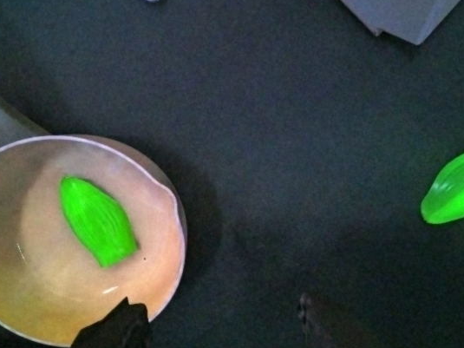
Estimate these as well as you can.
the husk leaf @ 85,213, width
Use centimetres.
approx. 3.1 centimetres
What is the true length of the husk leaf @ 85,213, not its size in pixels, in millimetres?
approx. 58 millimetres
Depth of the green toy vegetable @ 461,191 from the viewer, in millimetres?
approx. 141 millimetres
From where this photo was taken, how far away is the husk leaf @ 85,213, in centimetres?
approx. 13.4 centimetres
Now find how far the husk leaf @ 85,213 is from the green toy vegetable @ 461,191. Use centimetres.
approx. 22.8 centimetres
